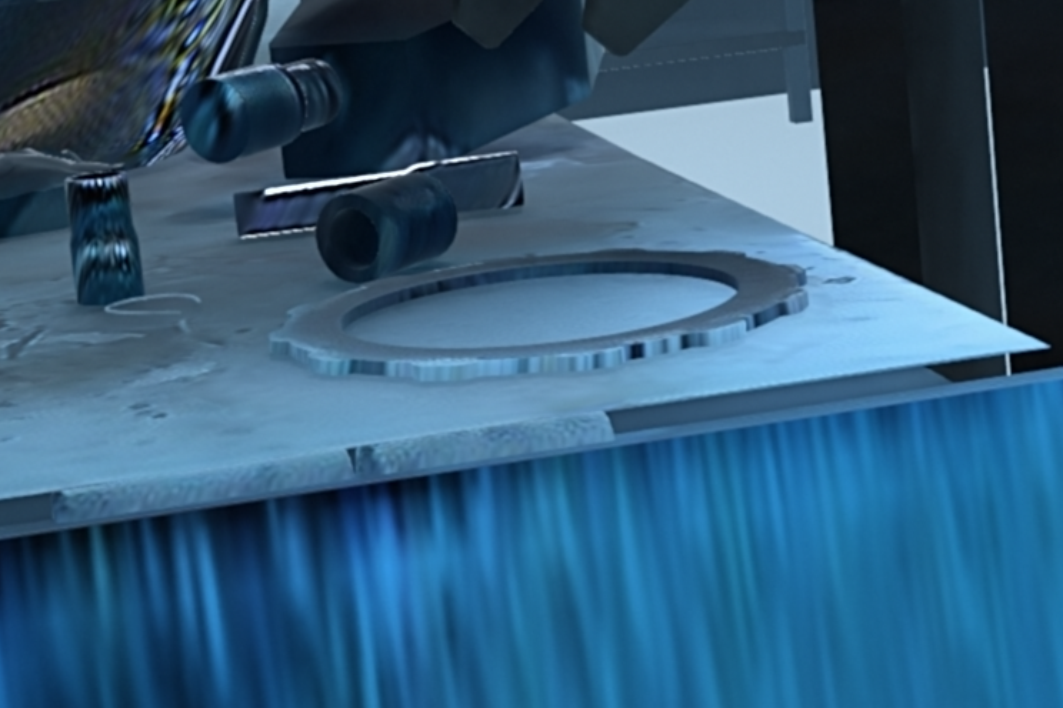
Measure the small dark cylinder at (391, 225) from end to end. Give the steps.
Real span ≈ 3.9 cm
Edge pixels: (318, 249), (455, 206)
Apparent span = √((455 - 318)² + (249 - 206)²) = 144 px
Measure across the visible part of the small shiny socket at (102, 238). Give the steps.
Real span ≈ 1.8 cm
Edge pixels: (70, 242), (138, 234)
Apparent span = √((138 - 70)² + (242 - 234)²) = 68 px
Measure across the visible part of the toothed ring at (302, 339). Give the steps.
Real span ≈ 12.2 cm
Edge pixels: (268, 336), (808, 292)
Apparent span = √((808 - 268)² + (336 - 292)²) = 542 px
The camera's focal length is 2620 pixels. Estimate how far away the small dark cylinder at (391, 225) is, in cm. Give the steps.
Depth = focal length × real span / apparent span = 2620 × 3.9 / 144 = 71.0 cm
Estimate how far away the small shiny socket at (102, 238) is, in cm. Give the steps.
Depth = focal length × real span / apparent span = 2620 × 1.8 / 68 = 69.4 cm
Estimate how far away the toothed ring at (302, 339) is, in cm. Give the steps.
Depth = focal length × real span / apparent span = 2620 × 12.2 / 542 = 59.0 cm
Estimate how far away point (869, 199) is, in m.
1.313
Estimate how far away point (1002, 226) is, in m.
1.269
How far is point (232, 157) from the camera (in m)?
0.806
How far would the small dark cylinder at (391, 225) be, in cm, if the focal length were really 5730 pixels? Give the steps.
Depth = focal length × real span / apparent span = 5730 × 3.9 / 144 = 155.2 cm
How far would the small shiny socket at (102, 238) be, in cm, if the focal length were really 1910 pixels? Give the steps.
Depth = focal length × real span / apparent span = 1910 × 1.8 / 68 = 50.6 cm
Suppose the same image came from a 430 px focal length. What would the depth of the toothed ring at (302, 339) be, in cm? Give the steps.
Depth = focal length × real span / apparent span = 430 × 12.2 / 542 = 9.7 cm
